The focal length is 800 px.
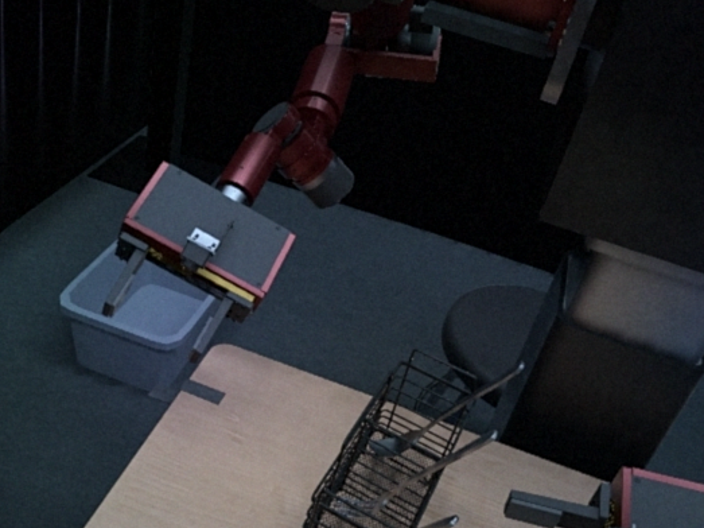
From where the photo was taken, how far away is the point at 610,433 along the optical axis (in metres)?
0.916

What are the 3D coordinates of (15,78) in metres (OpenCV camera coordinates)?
(-0.715, -0.394, 1.694)

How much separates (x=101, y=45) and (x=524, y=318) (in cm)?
121.7

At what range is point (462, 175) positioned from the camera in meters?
2.326

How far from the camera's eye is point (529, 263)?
2.416m

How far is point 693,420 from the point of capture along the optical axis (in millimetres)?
2026

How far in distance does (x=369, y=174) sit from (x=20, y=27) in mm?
1081

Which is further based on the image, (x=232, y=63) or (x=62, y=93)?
(x=232, y=63)

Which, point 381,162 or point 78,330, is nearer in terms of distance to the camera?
point 78,330

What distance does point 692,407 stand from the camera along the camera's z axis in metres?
2.069

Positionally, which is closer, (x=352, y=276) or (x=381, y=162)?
(x=352, y=276)

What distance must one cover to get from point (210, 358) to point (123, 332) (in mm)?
758

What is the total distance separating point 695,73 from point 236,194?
434 mm

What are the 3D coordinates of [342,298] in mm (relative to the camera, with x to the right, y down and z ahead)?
(-25, 91, 2128)

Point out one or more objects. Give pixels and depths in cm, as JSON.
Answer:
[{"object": "black wire cutlery basket", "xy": [349, 464], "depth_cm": 73.2}, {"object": "spoon", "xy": [486, 388], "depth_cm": 73.9}]

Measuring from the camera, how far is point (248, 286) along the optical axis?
0.758 m

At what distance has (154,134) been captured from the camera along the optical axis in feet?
7.706

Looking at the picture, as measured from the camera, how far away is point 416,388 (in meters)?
1.903
